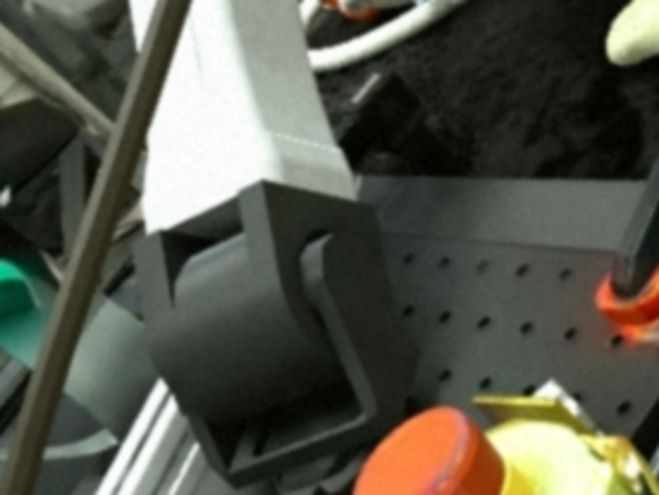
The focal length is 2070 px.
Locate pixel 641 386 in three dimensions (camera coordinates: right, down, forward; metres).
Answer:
(0.100, 0.045, 0.664)

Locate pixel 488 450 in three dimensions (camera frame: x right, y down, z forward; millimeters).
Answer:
(41, 52, 528)

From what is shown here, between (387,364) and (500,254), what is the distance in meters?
0.08

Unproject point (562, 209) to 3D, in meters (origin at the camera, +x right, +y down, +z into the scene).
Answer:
(0.090, -0.015, 0.804)

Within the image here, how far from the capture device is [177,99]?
75.5 cm

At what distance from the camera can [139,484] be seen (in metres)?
0.79

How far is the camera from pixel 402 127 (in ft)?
2.94

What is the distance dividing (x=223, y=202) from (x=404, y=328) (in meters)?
0.08

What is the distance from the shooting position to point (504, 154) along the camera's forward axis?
1.01m

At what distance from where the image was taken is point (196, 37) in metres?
0.76

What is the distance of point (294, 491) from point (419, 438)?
0.699 feet

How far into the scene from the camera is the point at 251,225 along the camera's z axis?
0.72m

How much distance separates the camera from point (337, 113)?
1186 mm

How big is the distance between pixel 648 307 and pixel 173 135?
18.7 cm

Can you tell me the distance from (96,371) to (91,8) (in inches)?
81.95

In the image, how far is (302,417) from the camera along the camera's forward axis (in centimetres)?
75.9

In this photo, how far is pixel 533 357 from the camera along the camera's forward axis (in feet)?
2.35

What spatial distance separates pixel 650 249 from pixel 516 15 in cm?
44.4
